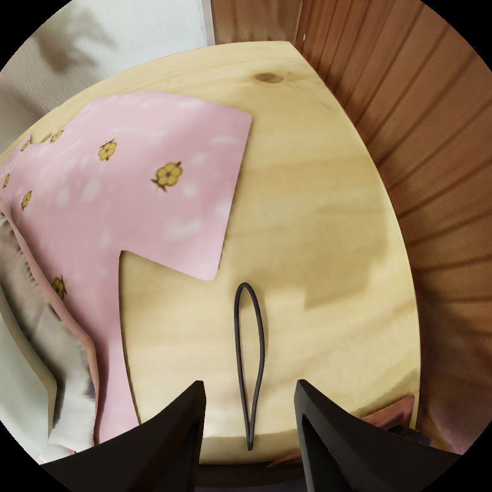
end-effector offset to pixel (169,198) (centimetres; positive means right and up and forward): [-5.1, +8.3, +6.6]
alignment offset from the gripper's centerline to pixel (171,193) (centimetres; count right and up as positive): [-5.0, +8.6]
Euclidean distance to pixel (300,68) from fingertips (centimetres): 27.9
pixel (171,193) distance along gripper axis (centimetres): 6.7
